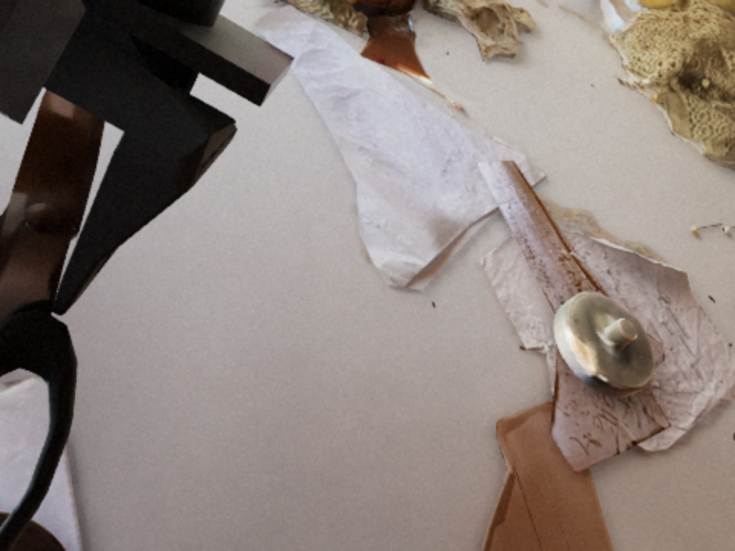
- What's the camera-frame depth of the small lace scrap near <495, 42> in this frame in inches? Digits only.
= 23.3
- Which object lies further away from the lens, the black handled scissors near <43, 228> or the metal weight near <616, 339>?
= metal weight
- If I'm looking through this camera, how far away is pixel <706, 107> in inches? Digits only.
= 26.3
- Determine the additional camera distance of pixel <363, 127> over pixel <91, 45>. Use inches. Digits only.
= 11.9
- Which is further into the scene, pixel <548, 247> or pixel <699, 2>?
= pixel <699, 2>
